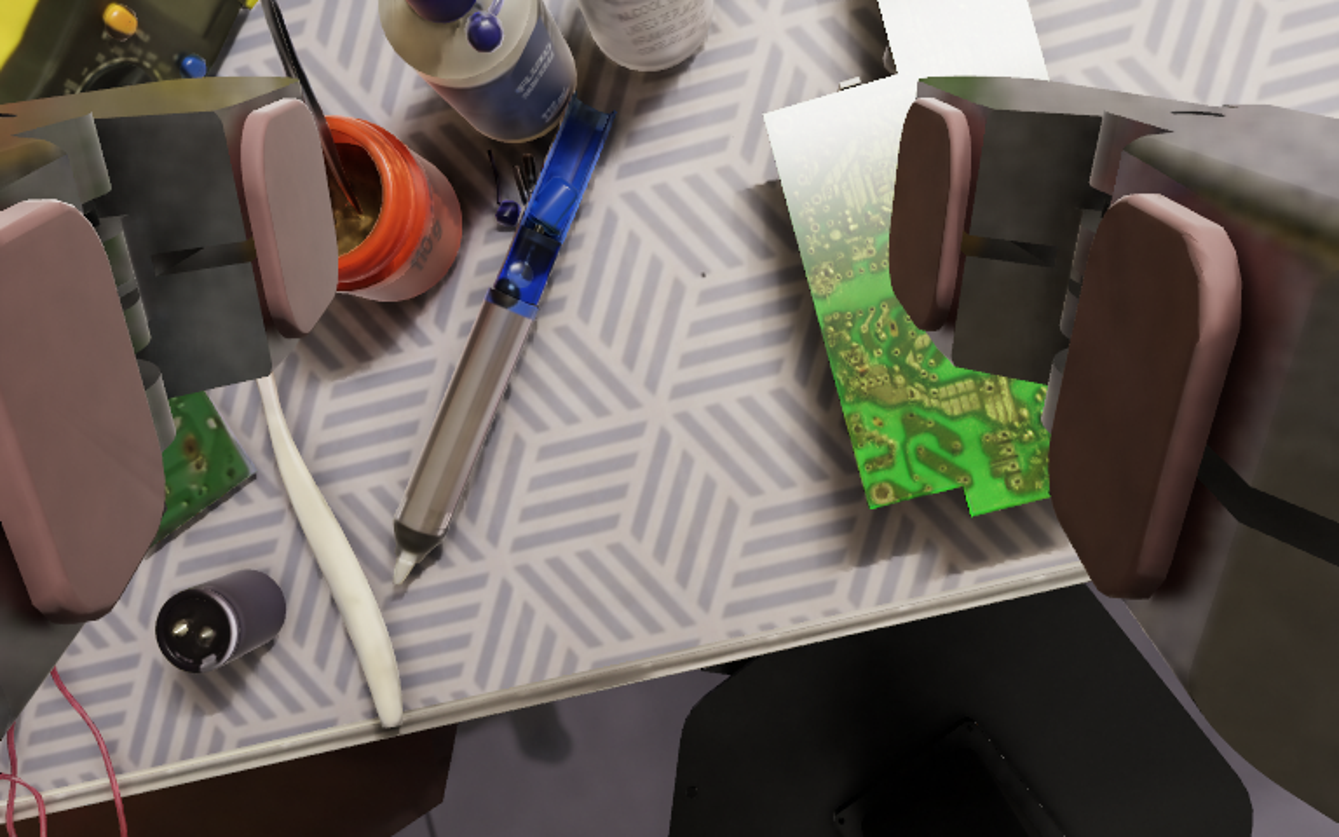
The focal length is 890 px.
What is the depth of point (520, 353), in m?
0.365
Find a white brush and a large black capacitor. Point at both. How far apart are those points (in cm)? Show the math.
White brush: pixel (382, 658), depth ~ 37.5 cm
Large black capacitor: pixel (227, 633), depth ~ 34.9 cm
Difference across the image ~ 5.5 cm
Depth difference = 37.5 - 34.9 = 2.6 cm
Straight-line distance = sqrt(difference across the image**2 + depth difference**2) = sqrt(5.5**2 + 2.6**2) = 6.1 cm
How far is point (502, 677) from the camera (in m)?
0.382
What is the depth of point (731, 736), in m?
0.928
